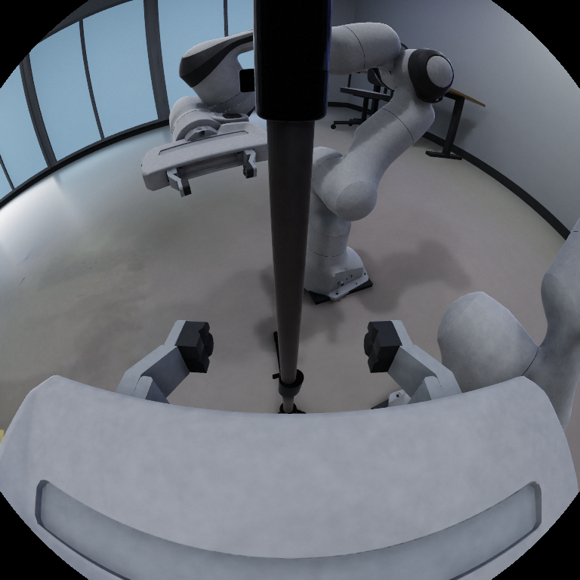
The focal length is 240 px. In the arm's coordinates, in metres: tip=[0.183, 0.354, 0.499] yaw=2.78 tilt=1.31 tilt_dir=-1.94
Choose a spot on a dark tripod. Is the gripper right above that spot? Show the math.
Dark tripod: at (303, 32)
Spot straight below the gripper: (287, 434)
Gap right in the picture ≈ 0.004 m
Gap up in the picture ≈ 0.039 m
Picture right, in the arm's axes = (cos(yaw), sin(yaw)) = (cos(2.78), sin(2.78)) = (-0.935, 0.354)
Picture up, in the arm's axes = (-sin(yaw), cos(yaw)) = (-0.354, -0.935)
Move = gap right × picture right + gap up × picture up = 0.004 × (-0.935, 0.354) + 0.039 × (-0.354, -0.935) = (-0.018, -0.035) m
Target = tip + move = (0.183, 0.354) + (-0.018, -0.035) = (0.165, 0.319) m
Distance to move = √((-0.018)² + (-0.035)²) = 0.039 m
Lined up (within 0.02 m)? 0.039 ≥ 0.02, so no
